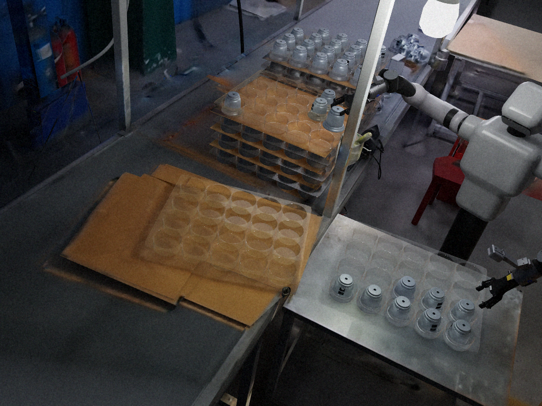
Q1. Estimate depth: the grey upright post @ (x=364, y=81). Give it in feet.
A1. 5.7 feet

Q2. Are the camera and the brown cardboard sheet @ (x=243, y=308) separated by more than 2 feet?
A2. yes

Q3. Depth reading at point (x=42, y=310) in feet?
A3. 5.3 feet

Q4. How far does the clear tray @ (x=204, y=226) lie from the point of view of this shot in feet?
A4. 6.4 feet

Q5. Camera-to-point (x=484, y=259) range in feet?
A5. 10.7 feet

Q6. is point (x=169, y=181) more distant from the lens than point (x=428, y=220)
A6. no

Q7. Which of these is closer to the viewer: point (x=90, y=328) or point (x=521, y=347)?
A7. point (x=90, y=328)

